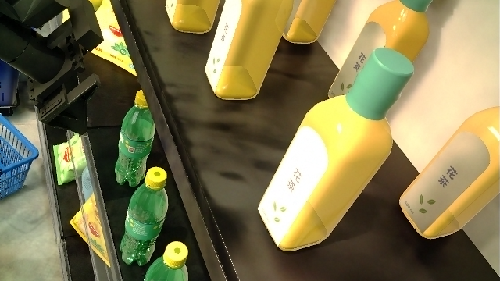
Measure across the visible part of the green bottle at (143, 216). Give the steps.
Actual span ≈ 6.2 cm
Edges: (127, 211), (164, 222)
Span in the image = √((164 − 127)² + (222 − 211)²) = 39 px
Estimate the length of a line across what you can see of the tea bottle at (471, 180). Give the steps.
Actual span ≈ 6.9 cm
Edges: (438, 152), (492, 198)
Span in the image = √((492 − 438)² + (198 − 152)²) = 71 px
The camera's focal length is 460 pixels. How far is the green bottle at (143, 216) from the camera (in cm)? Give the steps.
Depth = focal length × actual span / span in the image = 460 × 6.2 / 39 = 73.1 cm
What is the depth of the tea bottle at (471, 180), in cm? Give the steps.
Depth = focal length × actual span / span in the image = 460 × 6.9 / 71 = 44.7 cm
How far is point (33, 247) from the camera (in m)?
1.458
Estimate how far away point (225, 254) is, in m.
0.406
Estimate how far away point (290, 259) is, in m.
0.417
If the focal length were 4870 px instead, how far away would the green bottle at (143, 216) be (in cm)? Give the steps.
Depth = focal length × actual span / span in the image = 4870 × 6.2 / 39 = 774.2 cm
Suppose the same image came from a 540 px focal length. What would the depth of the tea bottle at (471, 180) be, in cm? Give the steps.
Depth = focal length × actual span / span in the image = 540 × 6.9 / 71 = 52.5 cm
